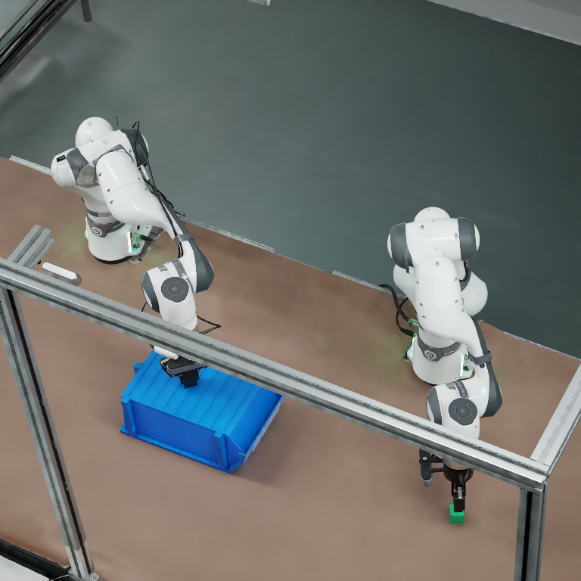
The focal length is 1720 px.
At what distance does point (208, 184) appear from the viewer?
246.14 inches

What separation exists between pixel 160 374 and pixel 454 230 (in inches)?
37.28

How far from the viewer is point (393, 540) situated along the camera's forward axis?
432.3 cm

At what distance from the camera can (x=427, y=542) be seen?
169.82 inches

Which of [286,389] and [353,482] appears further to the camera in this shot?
[353,482]

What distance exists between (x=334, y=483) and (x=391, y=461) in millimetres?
163

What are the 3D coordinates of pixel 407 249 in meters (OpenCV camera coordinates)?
(0.276, -0.097, 4.053)

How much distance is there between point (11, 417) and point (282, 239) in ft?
5.43

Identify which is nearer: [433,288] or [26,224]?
[433,288]

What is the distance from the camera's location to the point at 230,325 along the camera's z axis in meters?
4.83

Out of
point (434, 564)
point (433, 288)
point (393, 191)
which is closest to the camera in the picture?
point (433, 288)

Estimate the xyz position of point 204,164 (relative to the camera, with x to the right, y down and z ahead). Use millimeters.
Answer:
(-316, -464, 6323)

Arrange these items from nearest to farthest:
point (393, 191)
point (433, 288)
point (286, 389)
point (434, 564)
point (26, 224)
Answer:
point (286, 389) → point (433, 288) → point (434, 564) → point (26, 224) → point (393, 191)

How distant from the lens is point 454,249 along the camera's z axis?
159.48 inches

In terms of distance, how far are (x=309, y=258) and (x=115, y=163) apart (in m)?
1.74

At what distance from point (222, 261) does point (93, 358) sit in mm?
492

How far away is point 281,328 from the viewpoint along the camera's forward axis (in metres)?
4.80

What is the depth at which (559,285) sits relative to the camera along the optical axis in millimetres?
5826

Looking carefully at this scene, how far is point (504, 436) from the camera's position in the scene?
14.801ft

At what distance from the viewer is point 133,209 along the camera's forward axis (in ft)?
14.13

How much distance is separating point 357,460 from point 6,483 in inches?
36.44

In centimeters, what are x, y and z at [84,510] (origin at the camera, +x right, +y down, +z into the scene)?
(-53.4, 56.9, 444.4)

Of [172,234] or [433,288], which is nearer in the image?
[433,288]
